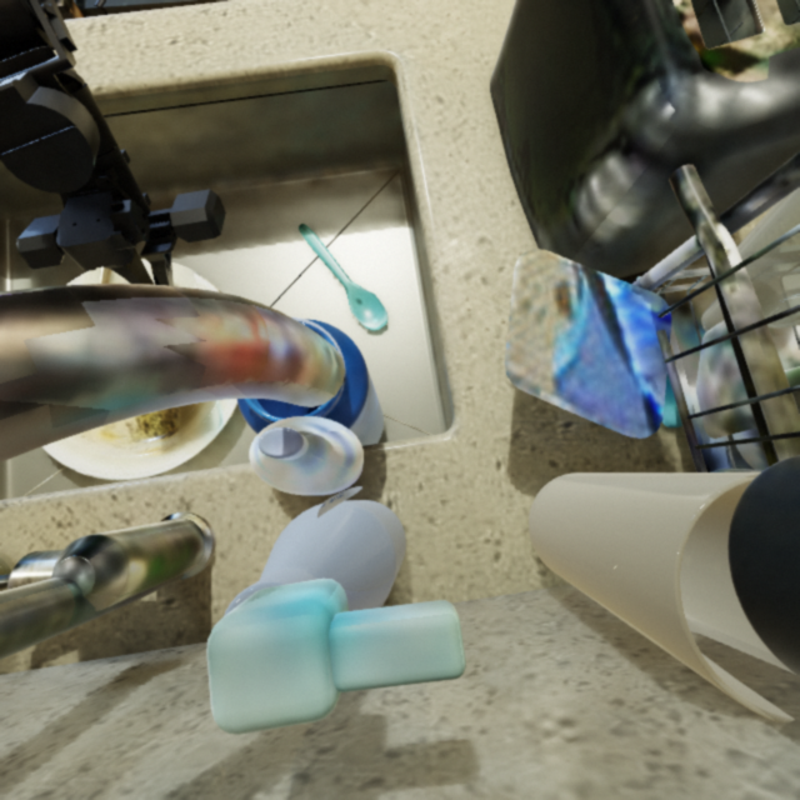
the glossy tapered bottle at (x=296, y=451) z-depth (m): 0.209
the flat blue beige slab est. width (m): 0.119
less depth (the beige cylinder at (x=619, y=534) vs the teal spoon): beige cylinder
